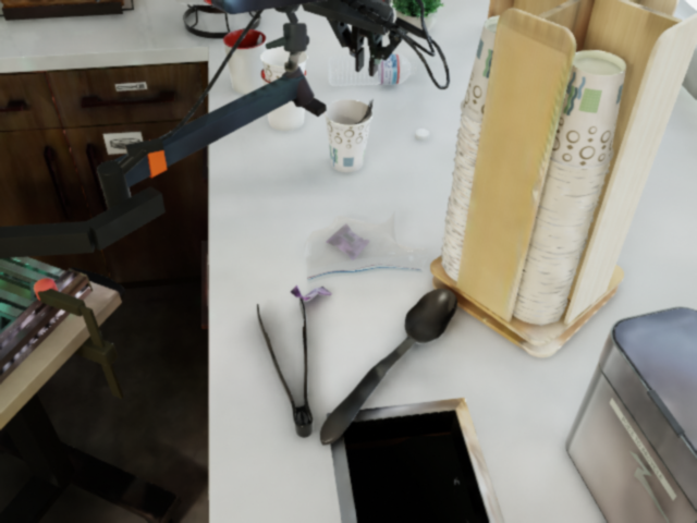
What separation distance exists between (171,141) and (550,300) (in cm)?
55.2

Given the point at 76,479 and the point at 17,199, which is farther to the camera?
the point at 17,199

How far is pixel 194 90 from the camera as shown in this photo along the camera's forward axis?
173.7cm

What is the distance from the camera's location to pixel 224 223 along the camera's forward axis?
119.5cm

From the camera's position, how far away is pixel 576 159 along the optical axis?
0.804 meters

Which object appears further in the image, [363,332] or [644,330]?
[363,332]

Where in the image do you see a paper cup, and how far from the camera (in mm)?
(349, 144), 1252 mm

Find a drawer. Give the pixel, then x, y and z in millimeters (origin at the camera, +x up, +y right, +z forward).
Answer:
(124,100), at (389, -542, 1695)

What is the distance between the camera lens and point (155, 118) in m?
1.772

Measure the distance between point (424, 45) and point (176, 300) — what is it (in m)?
1.124

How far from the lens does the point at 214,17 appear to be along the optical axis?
177.2 cm

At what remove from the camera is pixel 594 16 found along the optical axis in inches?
31.17

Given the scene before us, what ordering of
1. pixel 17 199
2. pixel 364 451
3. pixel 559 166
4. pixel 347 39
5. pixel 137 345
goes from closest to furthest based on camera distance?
1. pixel 559 166
2. pixel 364 451
3. pixel 347 39
4. pixel 17 199
5. pixel 137 345

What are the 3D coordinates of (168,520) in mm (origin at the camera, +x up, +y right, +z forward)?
(-592, -412, 1599)

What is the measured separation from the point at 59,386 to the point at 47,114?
2.525ft

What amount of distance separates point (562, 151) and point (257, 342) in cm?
49.2

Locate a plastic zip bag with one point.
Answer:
(358, 244)

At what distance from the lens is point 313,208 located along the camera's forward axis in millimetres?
1228

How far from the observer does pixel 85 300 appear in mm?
1152

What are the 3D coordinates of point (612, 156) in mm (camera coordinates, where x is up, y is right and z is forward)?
(124, 311, 823)

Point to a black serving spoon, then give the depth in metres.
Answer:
(438, 305), 1.038 metres
